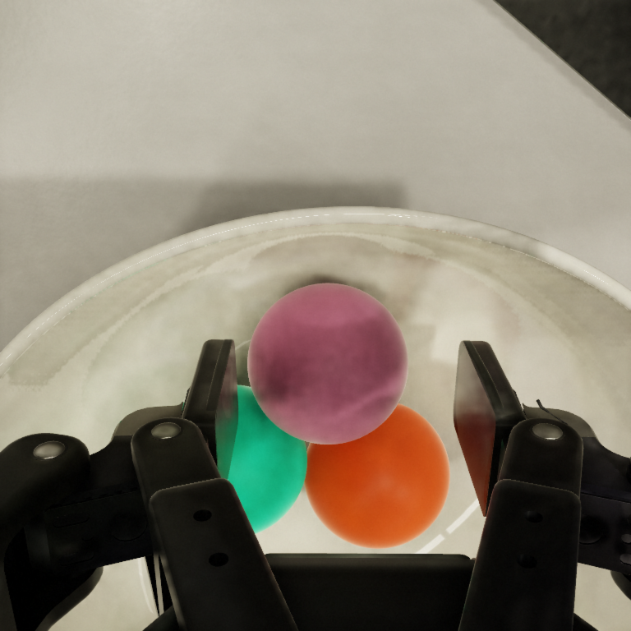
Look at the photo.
Euclidean the surface at x=189, y=597–the pink ball at x=300, y=366	0.085 m
sensor-to-surface at x=189, y=597 distance	0.088 m
the pink ball at x=300, y=366 distance from viewpoint	0.170 m
range to the surface at x=353, y=508	0.191 m
the surface at x=290, y=347 distance from viewpoint	0.171 m
the surface at x=353, y=508 distance from the surface at x=398, y=314	0.052 m
the surface at x=323, y=571 z-depth	0.101 m
the surface at x=398, y=314/the surface at x=184, y=499 closer to camera	The surface at x=184, y=499
